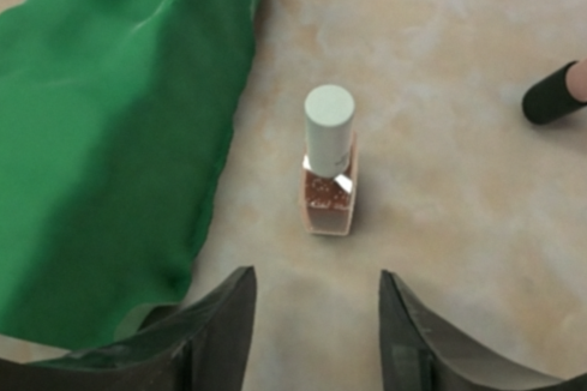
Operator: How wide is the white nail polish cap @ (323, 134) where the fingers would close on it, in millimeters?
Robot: 15 mm, roughly.
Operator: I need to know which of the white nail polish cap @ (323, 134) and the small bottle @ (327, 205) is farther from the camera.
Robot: It would be the small bottle.
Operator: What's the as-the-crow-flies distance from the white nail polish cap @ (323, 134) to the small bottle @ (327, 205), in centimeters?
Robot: Around 3.0 cm.
